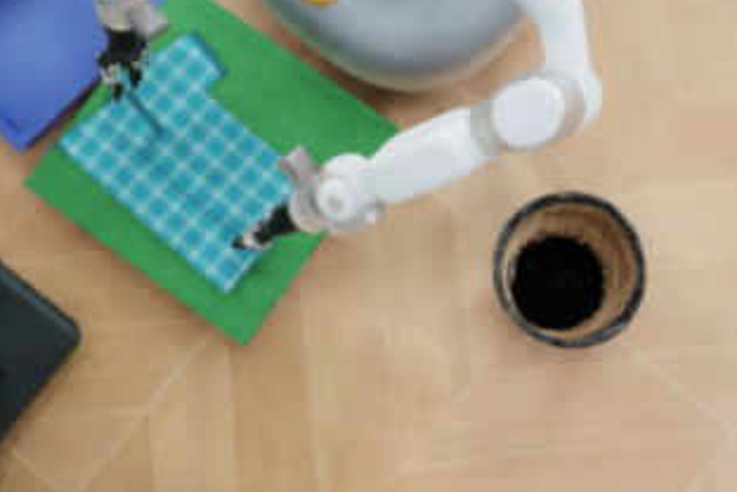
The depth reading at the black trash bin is 199 cm.
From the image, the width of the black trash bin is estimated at 23 cm.
